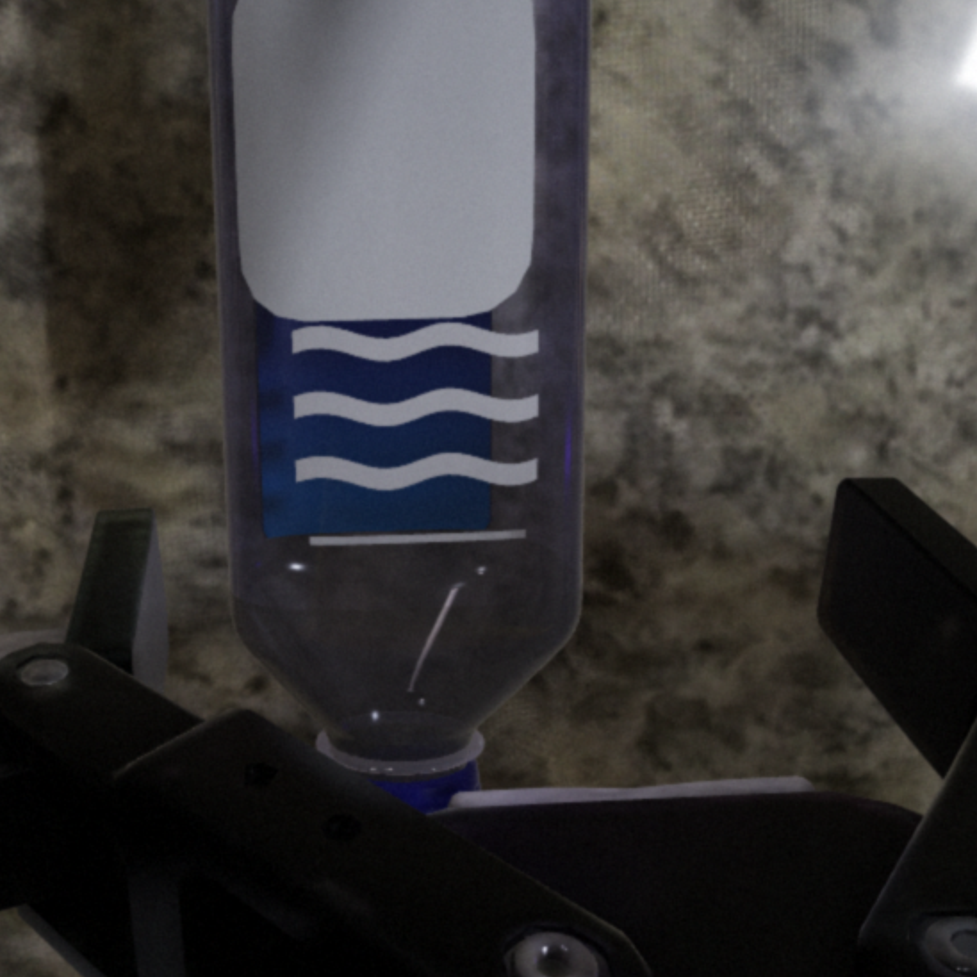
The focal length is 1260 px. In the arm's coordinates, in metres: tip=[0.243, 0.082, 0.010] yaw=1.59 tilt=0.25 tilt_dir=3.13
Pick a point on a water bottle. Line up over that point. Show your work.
Water bottle: at (416, 282)
Where the gripper would land: (453, 492)
Offset right in the picture ≈ -0.005 m
Offset up in the picture ≈ 0.032 m
Picture right, in the arm's axes = (cos(yaw), sin(yaw)) = (cos(1.59), sin(1.59)) = (-0.019, 1.000)
Picture up, in the arm's axes = (-sin(yaw), cos(yaw)) = (-1.000, -0.019)
Move = offset right * picture right + offset up * picture up = -0.005 * (-0.019, 1.000) + 0.032 * (-1.000, -0.019) = (-0.032, -0.006) m
New position = tip + move = (0.243, 0.082) + (-0.032, -0.006) = (0.211, 0.076) m
Length of the move = sqrt((-0.032)^2 + (-0.006)^2) = 0.033 m
Lined up to begin with (within 0.02 m)? 0.033 >= 0.02, so no
